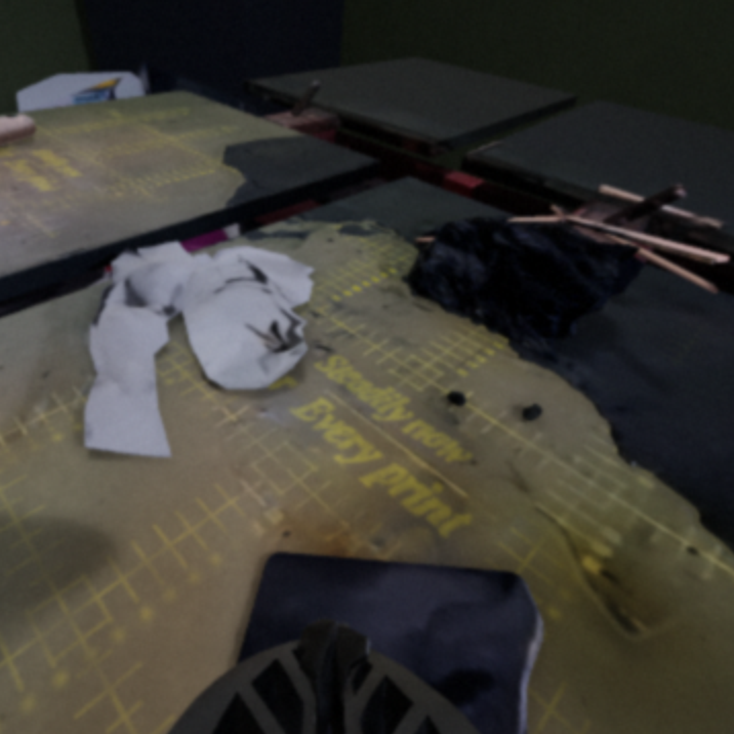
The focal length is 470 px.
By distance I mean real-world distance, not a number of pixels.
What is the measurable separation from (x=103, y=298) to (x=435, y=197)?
1.072ft

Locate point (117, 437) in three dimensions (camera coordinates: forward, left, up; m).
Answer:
(0.205, 0.116, -0.033)

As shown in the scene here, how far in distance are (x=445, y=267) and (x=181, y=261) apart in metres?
0.180

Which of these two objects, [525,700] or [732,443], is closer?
[525,700]

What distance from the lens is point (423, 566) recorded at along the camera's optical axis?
183 millimetres

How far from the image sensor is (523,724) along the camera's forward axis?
0.489 feet

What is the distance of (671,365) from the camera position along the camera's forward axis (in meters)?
0.309

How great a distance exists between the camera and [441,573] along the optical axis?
0.183 metres

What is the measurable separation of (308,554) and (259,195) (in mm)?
360

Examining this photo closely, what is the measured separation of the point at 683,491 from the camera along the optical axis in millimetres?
234

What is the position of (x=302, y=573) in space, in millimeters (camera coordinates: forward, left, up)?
(173, 25, -77)

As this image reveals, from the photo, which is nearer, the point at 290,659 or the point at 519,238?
the point at 290,659

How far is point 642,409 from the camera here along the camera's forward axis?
10.82 inches

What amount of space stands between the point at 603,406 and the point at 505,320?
7.4 cm

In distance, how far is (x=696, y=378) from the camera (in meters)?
0.303

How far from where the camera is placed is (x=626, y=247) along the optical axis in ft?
0.936

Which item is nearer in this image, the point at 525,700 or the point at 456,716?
the point at 456,716
